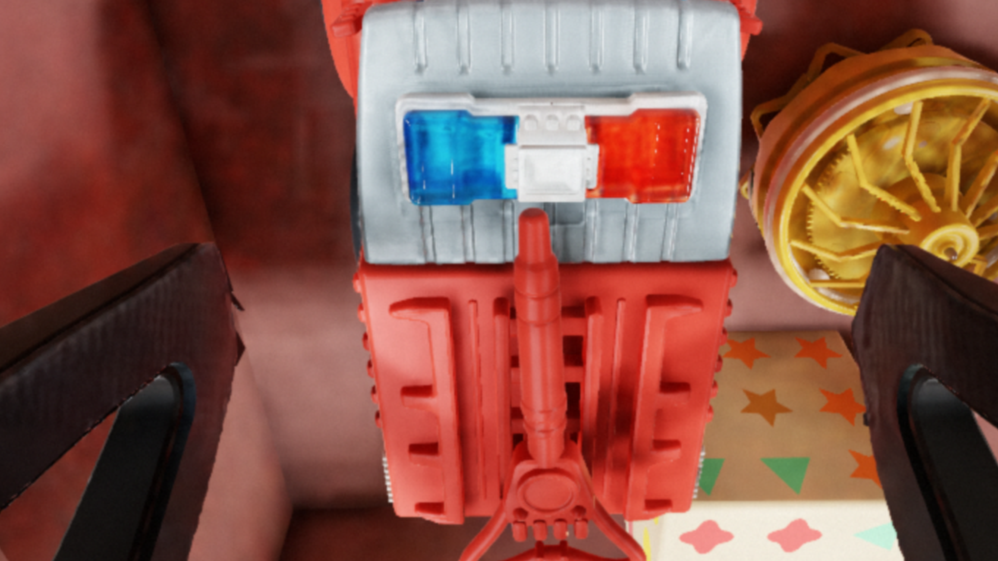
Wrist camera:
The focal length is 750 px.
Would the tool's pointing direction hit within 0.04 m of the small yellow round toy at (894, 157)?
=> no
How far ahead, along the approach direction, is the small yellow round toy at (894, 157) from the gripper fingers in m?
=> 0.043 m
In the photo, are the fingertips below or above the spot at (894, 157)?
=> below
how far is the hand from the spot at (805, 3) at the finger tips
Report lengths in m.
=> 0.084 m
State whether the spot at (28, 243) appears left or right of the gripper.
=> left
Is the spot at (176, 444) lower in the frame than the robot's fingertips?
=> yes
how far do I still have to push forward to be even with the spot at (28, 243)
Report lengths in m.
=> 0.014 m
